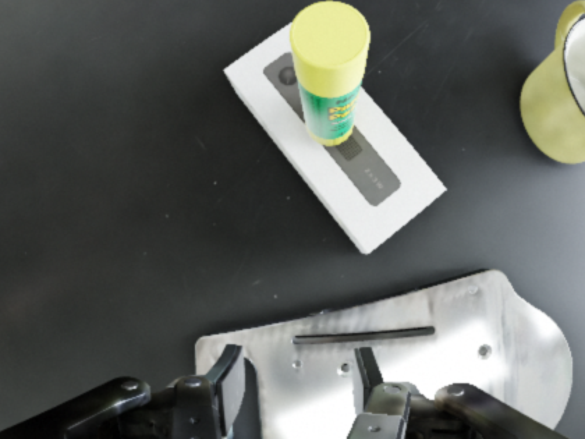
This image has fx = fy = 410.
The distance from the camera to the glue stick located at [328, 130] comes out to 215 mm.
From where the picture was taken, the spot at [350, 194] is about 247 mm away.
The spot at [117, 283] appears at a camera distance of 304 mm.
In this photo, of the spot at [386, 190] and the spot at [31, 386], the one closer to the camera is the spot at [386, 190].
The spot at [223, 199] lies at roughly 300 mm from the camera.
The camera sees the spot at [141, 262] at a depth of 303 mm.
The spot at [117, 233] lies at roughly 306 mm from the camera.
